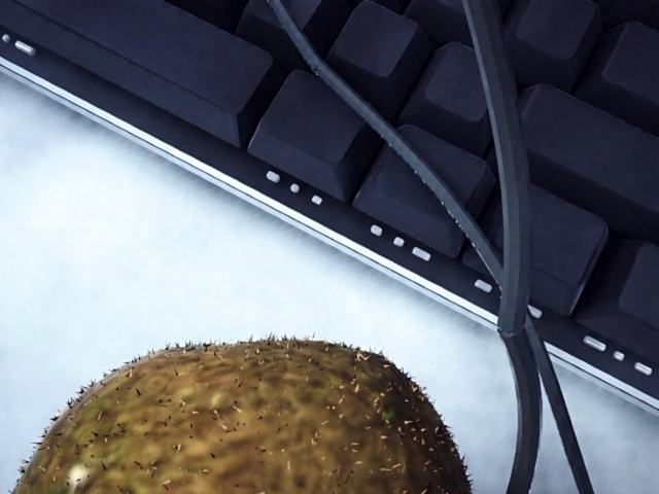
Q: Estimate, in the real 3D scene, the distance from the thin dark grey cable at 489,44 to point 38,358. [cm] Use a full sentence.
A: The thin dark grey cable at 489,44 and point 38,358 are 13 centimetres apart.
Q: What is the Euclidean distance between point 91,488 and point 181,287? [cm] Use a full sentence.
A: Point 91,488 and point 181,287 sit about 10 centimetres from each other.
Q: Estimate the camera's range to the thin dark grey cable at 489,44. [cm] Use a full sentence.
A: The photo places the thin dark grey cable at 489,44 at a depth of 6 centimetres.
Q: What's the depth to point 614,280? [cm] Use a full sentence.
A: Looking through the camera, point 614,280 is about 14 centimetres away.
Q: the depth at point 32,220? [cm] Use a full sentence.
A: From the look of it, point 32,220 is 17 centimetres from the camera.
